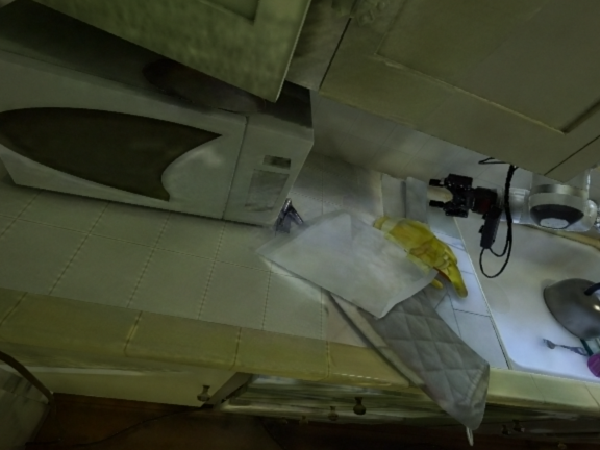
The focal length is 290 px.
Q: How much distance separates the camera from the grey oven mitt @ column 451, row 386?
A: 51 cm.
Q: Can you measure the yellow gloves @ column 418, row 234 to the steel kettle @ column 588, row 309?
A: 74 cm.
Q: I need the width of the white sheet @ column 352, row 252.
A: 30 cm.
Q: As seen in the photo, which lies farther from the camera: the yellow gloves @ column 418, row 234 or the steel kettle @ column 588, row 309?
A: The steel kettle.
